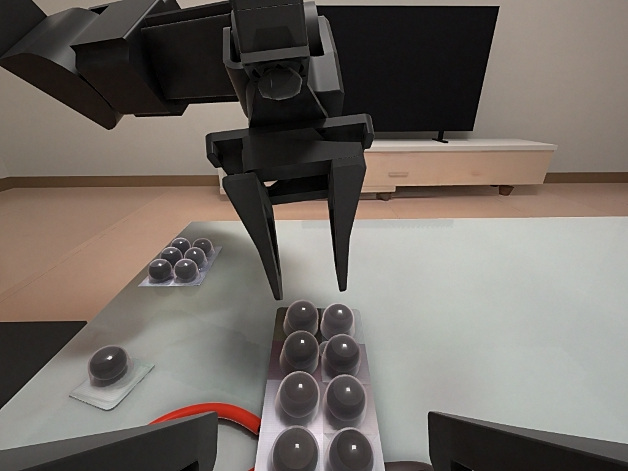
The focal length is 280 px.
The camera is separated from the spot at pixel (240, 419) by 17.0cm.
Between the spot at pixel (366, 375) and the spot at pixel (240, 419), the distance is 8.3cm.
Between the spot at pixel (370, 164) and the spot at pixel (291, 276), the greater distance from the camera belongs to the spot at pixel (370, 164).
